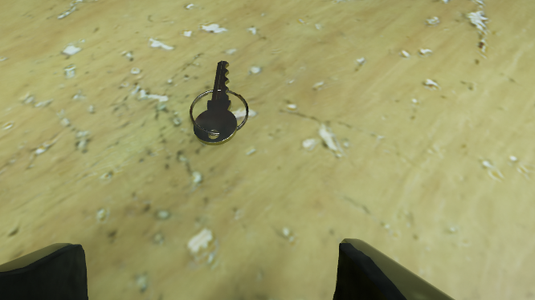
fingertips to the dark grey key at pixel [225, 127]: 0.078 m
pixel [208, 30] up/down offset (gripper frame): 0.029 m up
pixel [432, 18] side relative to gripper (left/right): right
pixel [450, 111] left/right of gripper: right
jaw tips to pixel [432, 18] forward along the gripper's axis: 0.129 m
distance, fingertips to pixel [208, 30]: 0.129 m
